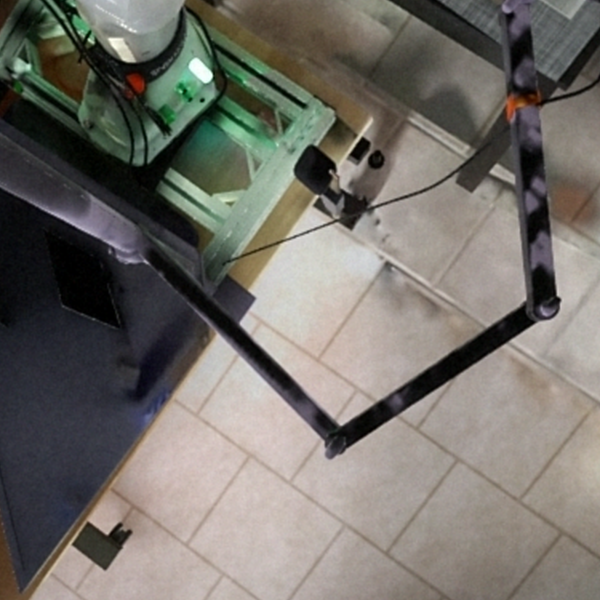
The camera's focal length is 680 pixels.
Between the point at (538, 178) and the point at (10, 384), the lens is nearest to the point at (538, 178).
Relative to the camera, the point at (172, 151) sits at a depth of 1036 mm.
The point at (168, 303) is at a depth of 920 mm.
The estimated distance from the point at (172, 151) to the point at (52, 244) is 239 mm.
